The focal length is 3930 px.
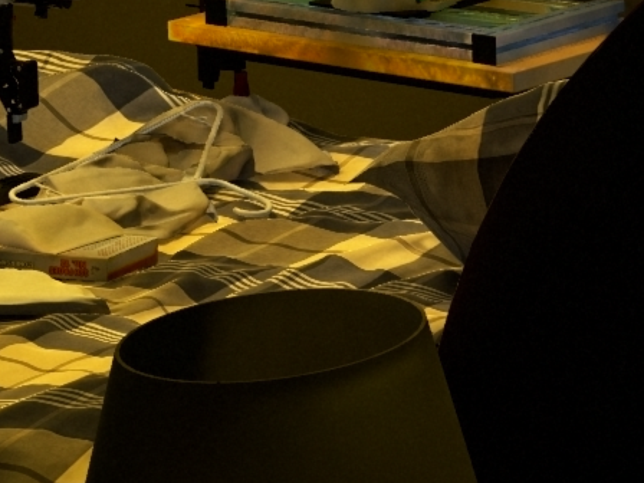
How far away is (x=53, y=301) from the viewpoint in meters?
4.228

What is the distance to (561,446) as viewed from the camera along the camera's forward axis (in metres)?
3.009

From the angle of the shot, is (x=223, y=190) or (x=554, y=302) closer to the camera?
(x=554, y=302)

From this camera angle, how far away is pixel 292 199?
4.759 m

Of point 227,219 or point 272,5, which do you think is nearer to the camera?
point 227,219

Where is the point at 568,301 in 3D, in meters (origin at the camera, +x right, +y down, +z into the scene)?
(0.186, 0.045, 2.969)

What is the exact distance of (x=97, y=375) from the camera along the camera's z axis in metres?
3.864

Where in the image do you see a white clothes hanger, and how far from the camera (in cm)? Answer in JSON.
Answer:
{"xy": [49, 200], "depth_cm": 463.9}

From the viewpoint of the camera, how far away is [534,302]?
2989 millimetres

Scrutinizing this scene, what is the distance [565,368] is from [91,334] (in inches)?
48.37

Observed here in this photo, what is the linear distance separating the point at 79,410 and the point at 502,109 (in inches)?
27.60

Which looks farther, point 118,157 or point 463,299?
point 118,157

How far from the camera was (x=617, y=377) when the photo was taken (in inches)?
118.79

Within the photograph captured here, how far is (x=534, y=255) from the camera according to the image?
2.978m

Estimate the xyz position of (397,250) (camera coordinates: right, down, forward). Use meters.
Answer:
(0.085, 0.011, 4.449)

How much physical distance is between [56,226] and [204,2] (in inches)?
33.48

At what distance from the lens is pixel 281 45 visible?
17.175 ft

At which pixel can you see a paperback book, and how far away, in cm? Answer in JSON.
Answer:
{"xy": [118, 253], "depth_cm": 445.8}

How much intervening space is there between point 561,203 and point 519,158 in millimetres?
48
